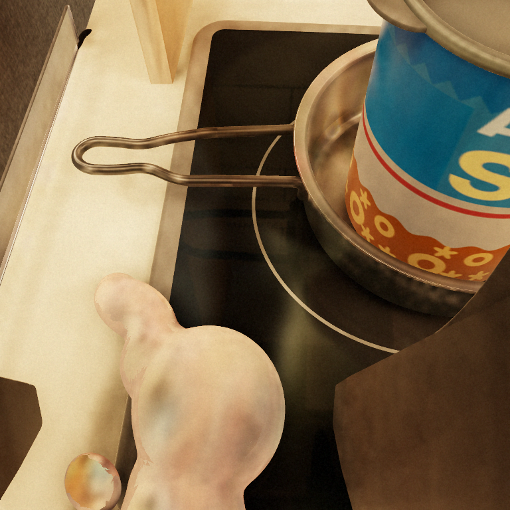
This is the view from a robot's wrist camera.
What 3D move, in the hand's own frame, puts the fingertips on the silver pot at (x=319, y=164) (mm)? Format: JSON Count right and down and forward as positive.
Answer:
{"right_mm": 39, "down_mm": -37, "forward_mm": 82}
How far does the camera sit from the point at (x=188, y=151) (mm)? Format: JSON
Answer:
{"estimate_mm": 189}
How far are the tips of the gripper jaws from the point at (x=305, y=208) (mm)? Format: JSON
Answer:
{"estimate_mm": 75}
Check whether the end effector's approach axis comes within 20 millimetres of the point at (x=188, y=151). Format: JSON
Answer:
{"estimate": false}
Figure out the three-component gripper-frame offset to the point at (x=54, y=220). Report lengths in mm. Format: JSON Count right and down and forward as positive.
Answer:
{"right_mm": -52, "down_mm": -21, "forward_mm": 70}
